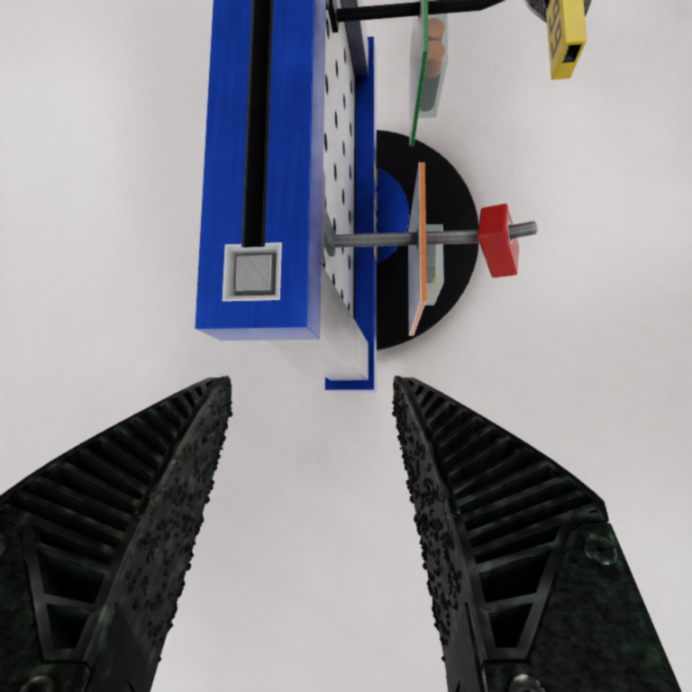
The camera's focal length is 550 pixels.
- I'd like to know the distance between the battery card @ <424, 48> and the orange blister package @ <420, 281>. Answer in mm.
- 95 mm
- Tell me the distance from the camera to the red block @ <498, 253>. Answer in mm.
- 205 mm
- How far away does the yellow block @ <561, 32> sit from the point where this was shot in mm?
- 188 mm
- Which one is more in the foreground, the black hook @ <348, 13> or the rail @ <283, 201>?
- The rail
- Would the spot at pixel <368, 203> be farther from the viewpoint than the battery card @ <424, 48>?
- Yep
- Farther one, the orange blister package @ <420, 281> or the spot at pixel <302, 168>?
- The orange blister package @ <420, 281>
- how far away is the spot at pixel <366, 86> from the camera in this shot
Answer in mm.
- 315 mm
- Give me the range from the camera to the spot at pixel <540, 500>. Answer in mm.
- 95 mm
